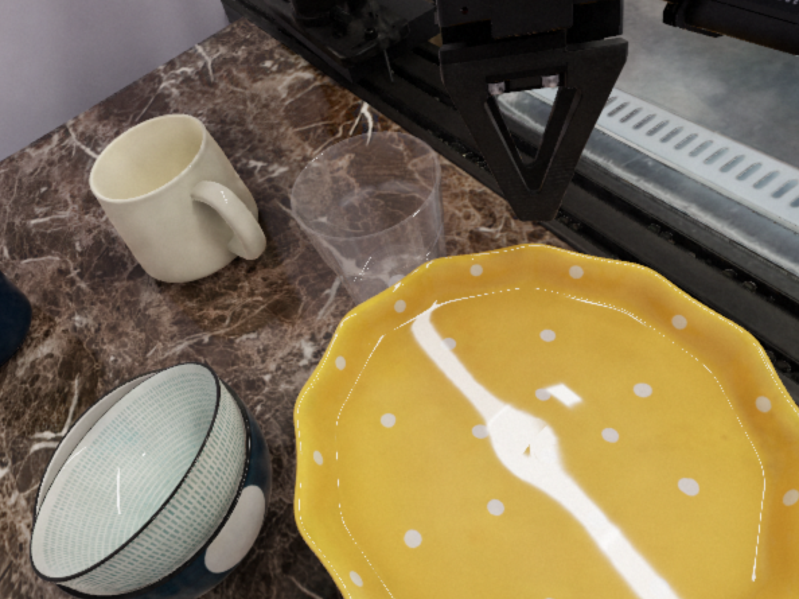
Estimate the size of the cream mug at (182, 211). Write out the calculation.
Real span ≈ 12.6 cm
Opposite edges: (128, 129), (221, 269)
Span in the image = sqrt((221 - 128)^2 + (269 - 129)^2) = 168 px
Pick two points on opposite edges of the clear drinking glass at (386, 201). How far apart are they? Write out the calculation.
Real span ≈ 7.7 cm
Opposite edges: (312, 243), (441, 172)
Span in the image = sqrt((441 - 312)^2 + (243 - 172)^2) = 147 px
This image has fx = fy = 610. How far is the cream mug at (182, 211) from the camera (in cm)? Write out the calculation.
Depth = focal length * real span / span in the image = 610 * 12.6 / 168 = 45.8 cm
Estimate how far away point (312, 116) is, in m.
0.55
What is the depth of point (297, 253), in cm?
44.4
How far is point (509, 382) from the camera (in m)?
0.27
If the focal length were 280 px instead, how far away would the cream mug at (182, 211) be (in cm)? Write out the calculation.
Depth = focal length * real span / span in the image = 280 * 12.6 / 168 = 21.0 cm
